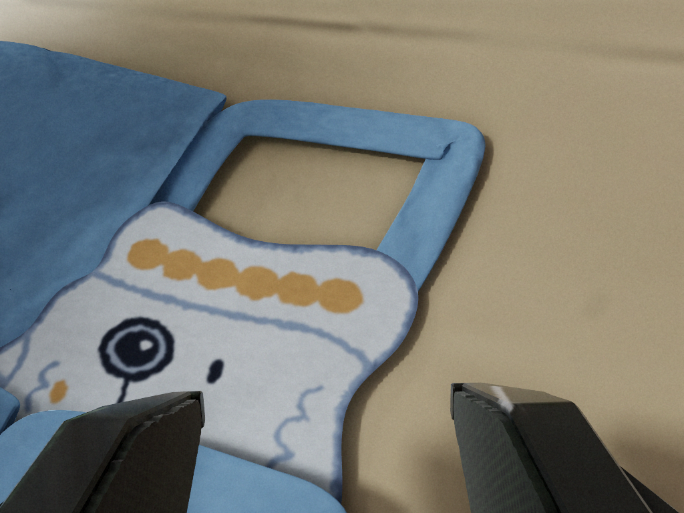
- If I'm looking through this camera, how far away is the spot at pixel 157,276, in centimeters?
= 16.3
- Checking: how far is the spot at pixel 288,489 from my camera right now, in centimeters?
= 12.1
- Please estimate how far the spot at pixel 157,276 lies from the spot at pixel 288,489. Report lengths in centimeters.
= 6.8
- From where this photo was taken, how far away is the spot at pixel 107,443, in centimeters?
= 6.3
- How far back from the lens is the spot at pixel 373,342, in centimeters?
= 14.8
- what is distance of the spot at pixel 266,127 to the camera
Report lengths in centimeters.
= 19.2
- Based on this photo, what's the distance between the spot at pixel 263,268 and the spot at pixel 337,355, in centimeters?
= 3.1
